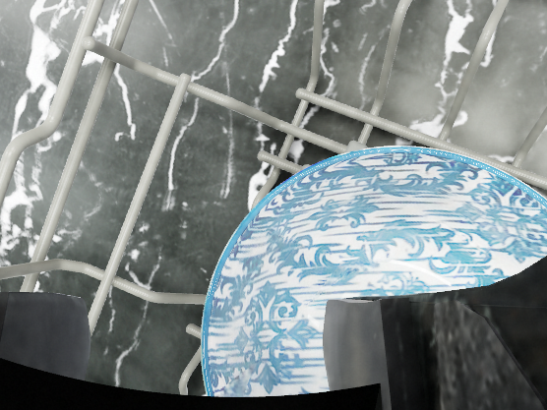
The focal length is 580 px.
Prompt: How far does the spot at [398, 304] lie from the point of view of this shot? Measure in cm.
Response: Around 8.0 cm.

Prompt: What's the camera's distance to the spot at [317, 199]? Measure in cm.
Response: Around 19.1 cm.

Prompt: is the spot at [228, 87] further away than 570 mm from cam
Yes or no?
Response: No

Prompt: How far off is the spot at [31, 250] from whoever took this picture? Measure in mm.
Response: Maybe 290 mm.

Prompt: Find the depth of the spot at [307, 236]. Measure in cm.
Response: 20.4 cm, roughly.

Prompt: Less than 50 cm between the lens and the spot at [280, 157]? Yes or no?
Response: Yes

